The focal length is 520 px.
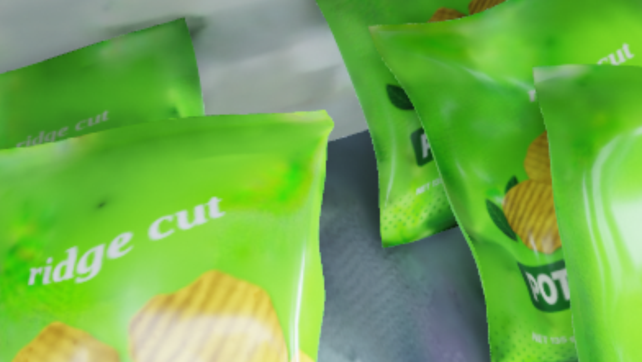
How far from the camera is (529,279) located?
0.298m

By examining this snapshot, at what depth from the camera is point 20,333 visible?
0.235 metres

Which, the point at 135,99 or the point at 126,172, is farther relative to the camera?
the point at 135,99

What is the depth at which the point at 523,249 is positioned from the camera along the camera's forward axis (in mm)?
293

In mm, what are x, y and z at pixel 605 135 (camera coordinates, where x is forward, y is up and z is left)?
(224, 20, -123)

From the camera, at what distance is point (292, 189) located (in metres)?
0.248

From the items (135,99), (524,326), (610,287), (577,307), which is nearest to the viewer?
(610,287)

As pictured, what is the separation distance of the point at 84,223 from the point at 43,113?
0.151 meters

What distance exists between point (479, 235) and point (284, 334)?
0.152 metres

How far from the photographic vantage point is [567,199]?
23.9cm

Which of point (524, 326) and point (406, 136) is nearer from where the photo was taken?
point (524, 326)

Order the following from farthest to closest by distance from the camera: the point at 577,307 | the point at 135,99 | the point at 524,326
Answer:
the point at 135,99
the point at 524,326
the point at 577,307

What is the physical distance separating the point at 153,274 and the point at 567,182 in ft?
0.634

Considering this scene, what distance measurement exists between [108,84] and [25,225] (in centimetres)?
13.6

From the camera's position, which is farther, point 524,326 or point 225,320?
point 524,326

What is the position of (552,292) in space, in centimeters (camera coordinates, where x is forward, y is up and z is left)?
(28.6, -6.1, -12.7)

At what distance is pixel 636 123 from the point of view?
0.220 metres

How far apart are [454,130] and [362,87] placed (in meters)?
0.085

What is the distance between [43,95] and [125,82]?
2.33 inches

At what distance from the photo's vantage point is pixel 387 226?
14.77 inches

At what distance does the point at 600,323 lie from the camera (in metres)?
0.236

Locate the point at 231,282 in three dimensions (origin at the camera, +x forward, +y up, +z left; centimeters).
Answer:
(23.7, -4.6, 4.0)

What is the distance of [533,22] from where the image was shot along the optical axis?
0.974ft
